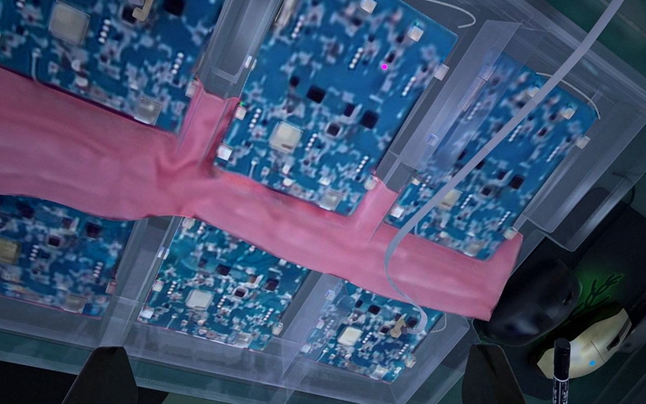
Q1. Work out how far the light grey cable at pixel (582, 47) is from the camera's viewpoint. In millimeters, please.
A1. Looks like 253 mm.

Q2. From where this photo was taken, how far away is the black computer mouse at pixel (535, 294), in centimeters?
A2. It's about 44.9 cm away.

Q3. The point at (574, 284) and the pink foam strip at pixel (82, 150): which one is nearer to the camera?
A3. The pink foam strip at pixel (82, 150) is closest.

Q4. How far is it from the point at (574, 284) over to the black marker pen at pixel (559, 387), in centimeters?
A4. Around 16.3 cm.

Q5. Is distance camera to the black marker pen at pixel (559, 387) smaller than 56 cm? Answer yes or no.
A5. Yes

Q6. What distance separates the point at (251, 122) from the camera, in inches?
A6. It's 11.3 in away.

